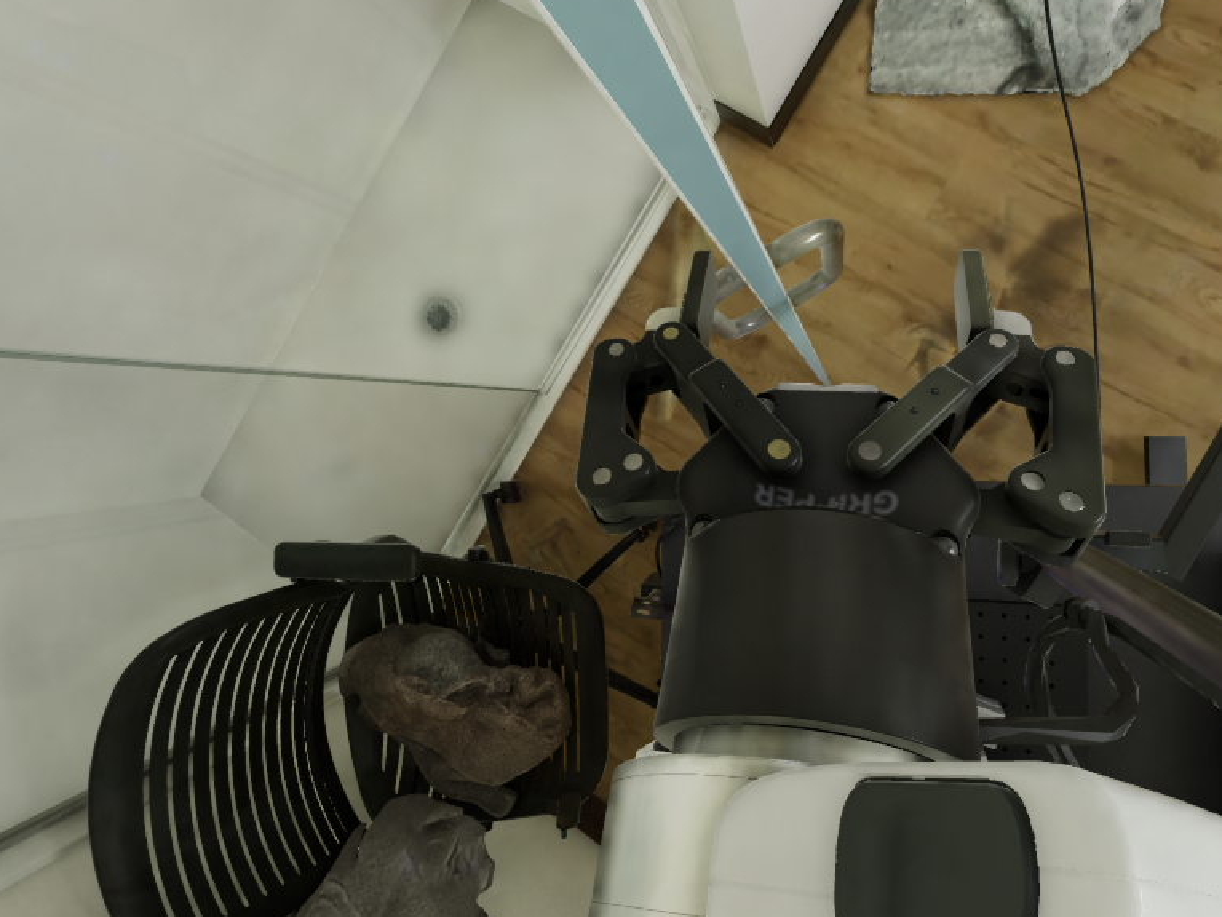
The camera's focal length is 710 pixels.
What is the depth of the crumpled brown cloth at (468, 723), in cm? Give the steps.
Physical size ≈ 30.8 cm
Edge pixels: (378, 719), (568, 728)
Size in pixels = √((568 − 378)² + (728 − 719)²) = 190 px
Distance = focal length × physical size / size in pixels = 710 × 30.8 / 190 = 115.1 cm
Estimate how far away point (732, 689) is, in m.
0.143
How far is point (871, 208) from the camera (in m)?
1.613
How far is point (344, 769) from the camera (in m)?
1.375
